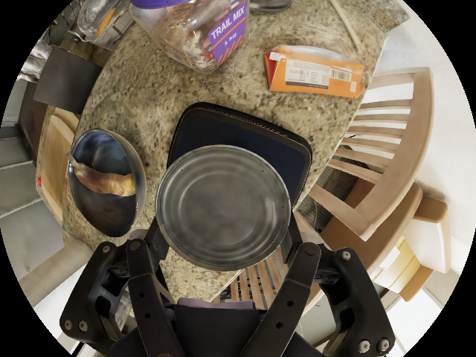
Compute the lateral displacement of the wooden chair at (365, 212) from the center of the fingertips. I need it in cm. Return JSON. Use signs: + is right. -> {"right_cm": 23.6}
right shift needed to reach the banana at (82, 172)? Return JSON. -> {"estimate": false}
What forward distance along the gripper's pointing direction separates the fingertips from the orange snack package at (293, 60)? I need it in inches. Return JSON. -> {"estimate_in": 6.4}
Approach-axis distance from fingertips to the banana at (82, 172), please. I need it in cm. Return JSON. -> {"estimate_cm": 9.5}
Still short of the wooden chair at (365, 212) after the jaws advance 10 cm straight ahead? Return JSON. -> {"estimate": false}
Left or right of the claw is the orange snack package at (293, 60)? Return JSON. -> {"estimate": "right"}
